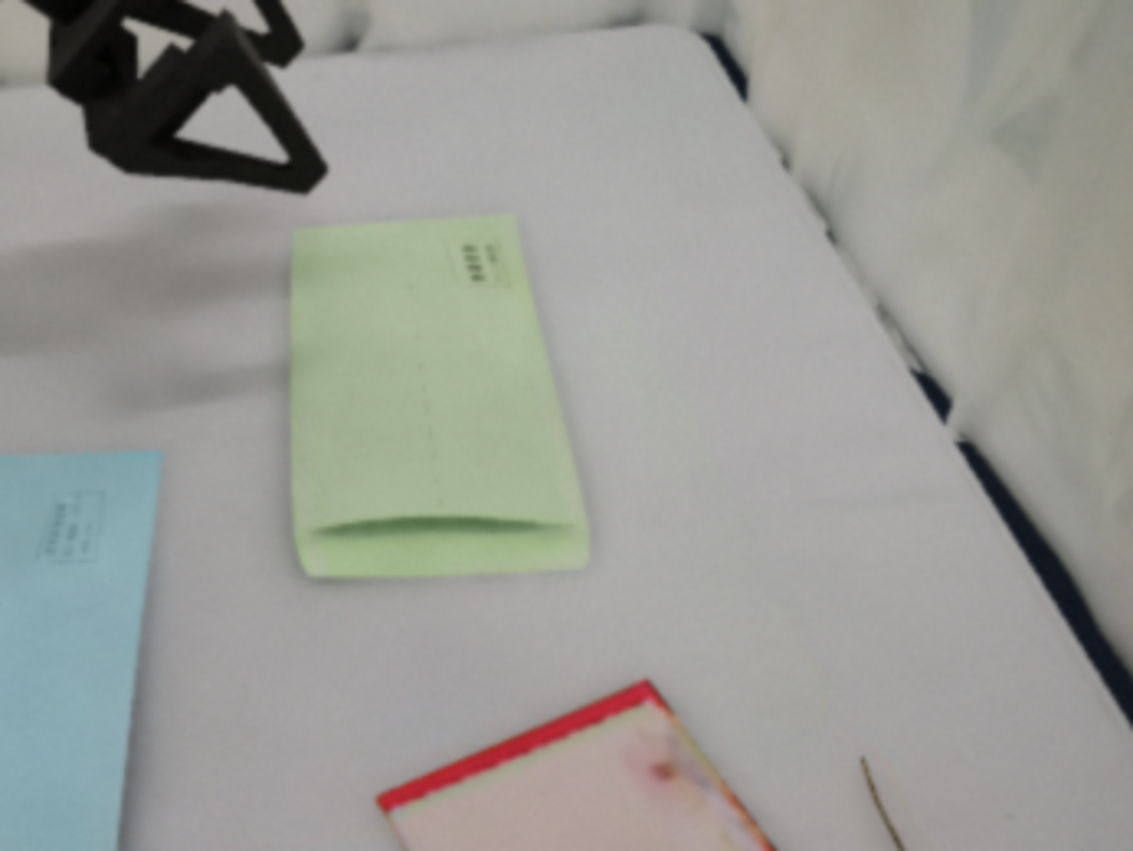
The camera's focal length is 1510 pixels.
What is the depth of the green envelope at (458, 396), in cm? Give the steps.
Physical size ≈ 11.1 cm
Endpoints: (291, 409), (556, 390)
Size in the image = √((556 − 291)² + (409 − 390)²) = 266 px
Distance = focal length × physical size ÷ size in the image = 1510 × 11.1 ÷ 266 = 63.0 cm
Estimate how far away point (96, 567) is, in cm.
56.8
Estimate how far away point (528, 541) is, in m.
0.579
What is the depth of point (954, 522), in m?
0.588
